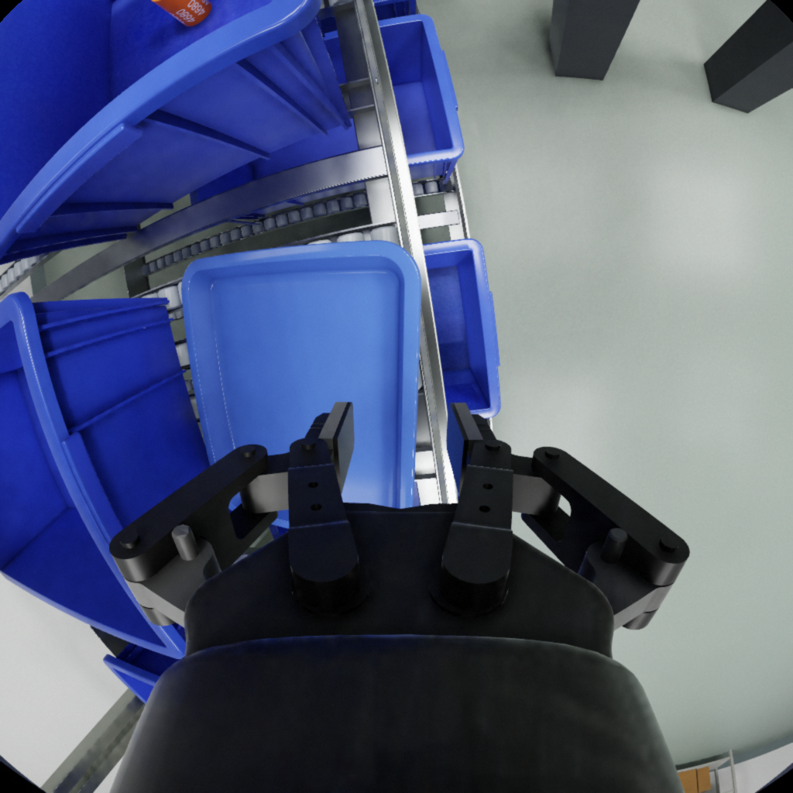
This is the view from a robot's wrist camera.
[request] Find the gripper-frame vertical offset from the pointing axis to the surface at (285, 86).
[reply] Up by 20.1cm.
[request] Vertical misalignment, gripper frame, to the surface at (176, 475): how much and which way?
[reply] Down by 14.2cm.
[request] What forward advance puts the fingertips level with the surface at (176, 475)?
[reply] Approximately 16.7cm.
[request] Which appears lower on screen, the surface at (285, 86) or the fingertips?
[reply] The fingertips.
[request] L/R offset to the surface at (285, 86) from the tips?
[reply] Left by 7.9cm.
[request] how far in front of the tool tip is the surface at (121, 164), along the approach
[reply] Approximately 10.0cm.
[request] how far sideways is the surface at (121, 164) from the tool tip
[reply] Left by 21.2cm.
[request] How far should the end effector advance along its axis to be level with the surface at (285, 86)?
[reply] Approximately 11.0cm.
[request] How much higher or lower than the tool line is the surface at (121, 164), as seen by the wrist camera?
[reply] Up by 16.5cm.
